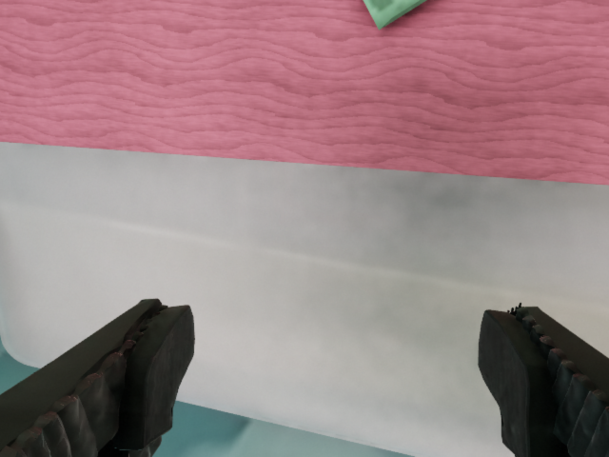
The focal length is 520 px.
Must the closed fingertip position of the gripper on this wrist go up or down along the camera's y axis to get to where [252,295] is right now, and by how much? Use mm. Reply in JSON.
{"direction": "down", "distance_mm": 27}

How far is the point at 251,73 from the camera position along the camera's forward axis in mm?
214

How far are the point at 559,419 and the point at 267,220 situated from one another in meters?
0.274

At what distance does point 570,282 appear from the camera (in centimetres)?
30.7

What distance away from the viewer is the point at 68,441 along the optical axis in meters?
0.066

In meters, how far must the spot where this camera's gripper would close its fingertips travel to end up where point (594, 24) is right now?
0.154

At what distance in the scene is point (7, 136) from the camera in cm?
25.5

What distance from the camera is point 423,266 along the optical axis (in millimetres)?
325

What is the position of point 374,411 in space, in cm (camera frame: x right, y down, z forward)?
(5.2, 13.5, 38.1)

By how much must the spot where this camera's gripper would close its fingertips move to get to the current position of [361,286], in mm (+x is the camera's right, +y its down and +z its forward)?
(31, 18, 242)

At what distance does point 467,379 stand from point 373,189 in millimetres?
149

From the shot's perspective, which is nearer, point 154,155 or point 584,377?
point 584,377

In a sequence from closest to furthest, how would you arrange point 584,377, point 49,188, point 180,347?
point 584,377 → point 180,347 → point 49,188

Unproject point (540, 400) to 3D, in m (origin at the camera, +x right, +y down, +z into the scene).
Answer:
(0.035, 0.025, 0.076)

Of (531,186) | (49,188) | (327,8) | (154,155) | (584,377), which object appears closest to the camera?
(584,377)

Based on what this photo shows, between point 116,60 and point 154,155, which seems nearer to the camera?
point 116,60

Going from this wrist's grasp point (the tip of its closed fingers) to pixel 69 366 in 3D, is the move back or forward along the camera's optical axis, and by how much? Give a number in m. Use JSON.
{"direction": "back", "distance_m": 0.026}

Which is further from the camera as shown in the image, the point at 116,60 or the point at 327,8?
the point at 116,60

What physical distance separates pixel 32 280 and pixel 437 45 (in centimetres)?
35.4

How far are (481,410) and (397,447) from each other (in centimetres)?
7.2

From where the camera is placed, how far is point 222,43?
212mm

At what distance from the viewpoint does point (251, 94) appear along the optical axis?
0.218 meters

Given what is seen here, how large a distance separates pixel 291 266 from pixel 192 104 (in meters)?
0.151

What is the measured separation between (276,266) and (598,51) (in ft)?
0.744

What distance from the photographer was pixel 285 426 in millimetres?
408

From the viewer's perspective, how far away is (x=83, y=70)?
0.232 m

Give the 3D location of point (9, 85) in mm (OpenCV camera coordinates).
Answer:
(-136, -66, 243)
